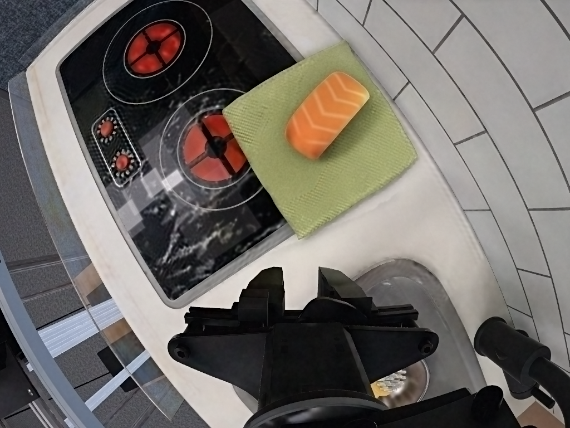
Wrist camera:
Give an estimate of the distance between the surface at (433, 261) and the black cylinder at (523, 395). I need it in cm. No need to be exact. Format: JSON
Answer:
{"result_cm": 14}
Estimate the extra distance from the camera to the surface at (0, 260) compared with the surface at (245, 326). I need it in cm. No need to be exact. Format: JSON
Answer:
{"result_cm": 9}
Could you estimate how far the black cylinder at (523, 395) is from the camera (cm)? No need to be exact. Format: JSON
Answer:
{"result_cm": 14}
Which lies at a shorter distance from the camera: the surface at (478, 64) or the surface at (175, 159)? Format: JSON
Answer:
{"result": "surface at (478, 64)"}
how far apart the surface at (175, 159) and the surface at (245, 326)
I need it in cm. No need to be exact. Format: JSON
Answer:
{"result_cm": 14}
